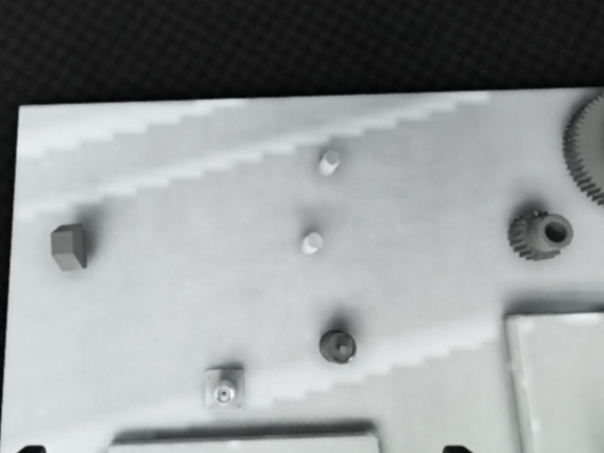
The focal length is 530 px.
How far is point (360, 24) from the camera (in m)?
0.289
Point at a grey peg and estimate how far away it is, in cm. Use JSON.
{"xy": [66, 248], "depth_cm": 22.9}
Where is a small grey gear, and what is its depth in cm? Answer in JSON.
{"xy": [536, 227], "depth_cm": 23.7}
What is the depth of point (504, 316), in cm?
24.7
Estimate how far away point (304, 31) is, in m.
0.288
